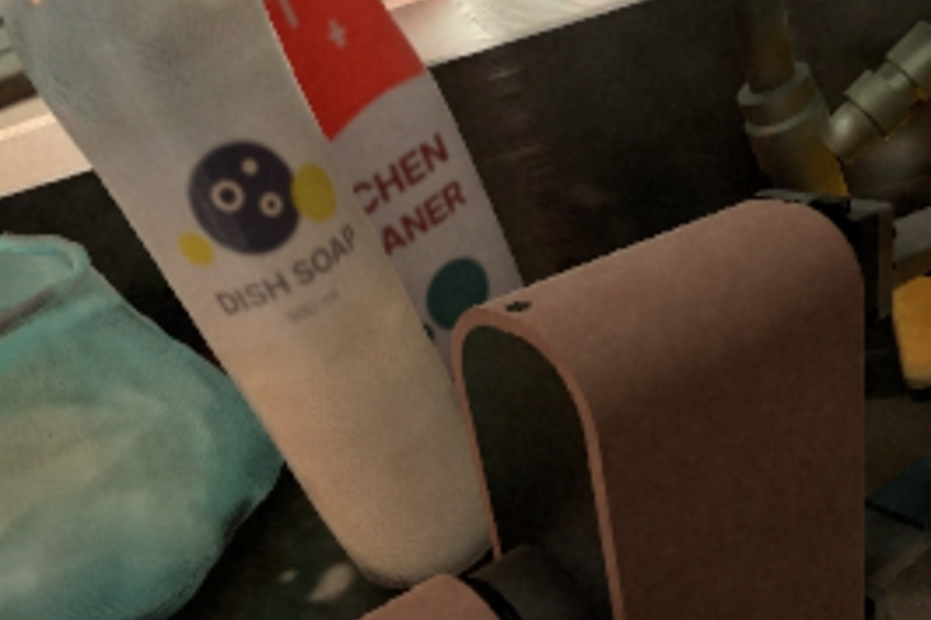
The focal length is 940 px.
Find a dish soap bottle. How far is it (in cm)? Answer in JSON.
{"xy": [208, 127], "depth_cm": 23.4}
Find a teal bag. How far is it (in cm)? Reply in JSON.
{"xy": [15, 492], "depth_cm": 33.4}
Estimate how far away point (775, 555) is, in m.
0.216
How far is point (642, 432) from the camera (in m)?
0.176
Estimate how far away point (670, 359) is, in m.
0.178
